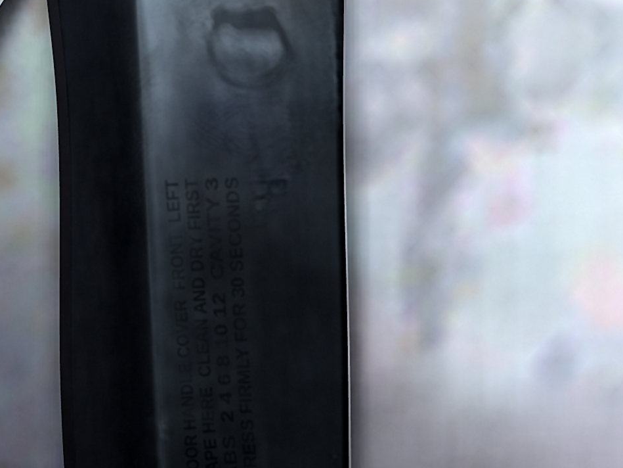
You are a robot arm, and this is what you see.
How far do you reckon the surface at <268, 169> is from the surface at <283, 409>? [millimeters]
34mm
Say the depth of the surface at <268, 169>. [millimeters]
116mm
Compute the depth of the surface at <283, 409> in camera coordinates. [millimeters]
123mm
